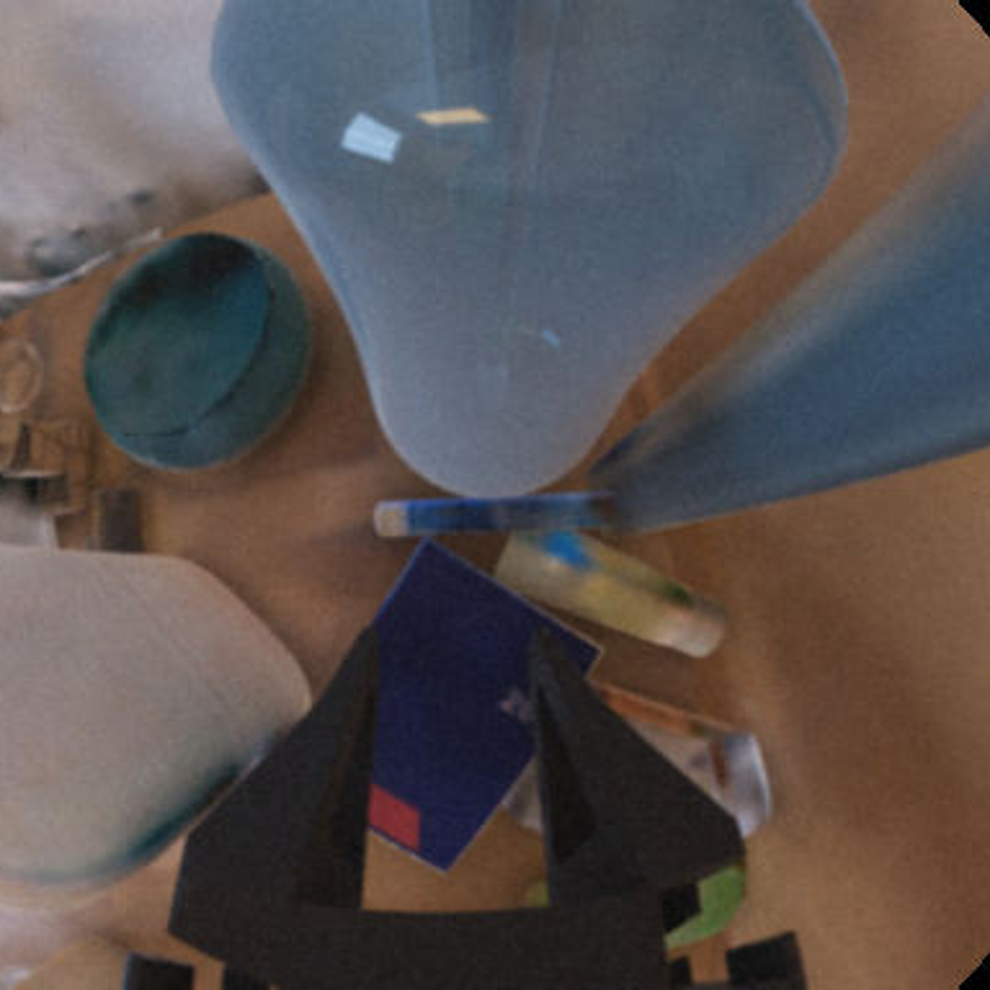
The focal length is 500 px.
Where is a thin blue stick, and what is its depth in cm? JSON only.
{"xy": [390, 516], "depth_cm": 15.1}
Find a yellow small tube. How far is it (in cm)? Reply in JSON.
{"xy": [620, 596], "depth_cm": 13.9}
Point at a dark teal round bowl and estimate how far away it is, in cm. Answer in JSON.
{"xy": [271, 411], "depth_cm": 15.7}
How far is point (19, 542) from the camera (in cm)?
15.1
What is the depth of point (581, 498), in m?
0.140
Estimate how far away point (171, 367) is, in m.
0.143
